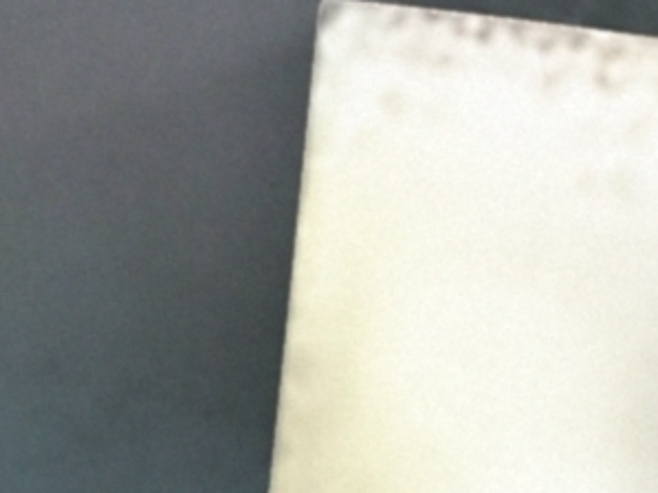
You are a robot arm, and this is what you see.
Length of the straight line joining the white box at (557, 265) and the point at (78, 159)?
Options: 0.145 metres | 0.093 metres
Answer: 0.093 metres
farther from camera: the white box at (557, 265) than the point at (78, 159)?
Options: Yes | No
Answer: No
Quick one: depth of the point at (71, 29)?
Options: 0.242 metres | 0.072 metres | 0.132 metres
Answer: 0.242 metres
Find the distance between the point at (251, 379) and the camera.
Options: 0.687 metres | 0.411 metres | 1.148 metres | 0.245 metres
Answer: 0.245 metres
How far from the camera would you say the point at (1, 139) is?
Options: 0.537 metres | 0.113 metres | 0.052 metres | 0.246 metres
Answer: 0.246 metres
Could you estimate how far the point at (234, 62) is from the camera?
Options: 0.238 metres | 0.339 metres
Answer: 0.238 metres
I'm wondering how far the point at (251, 379) is from the point at (1, 139).
Options: 0.055 metres | 0.030 metres
Answer: 0.055 metres
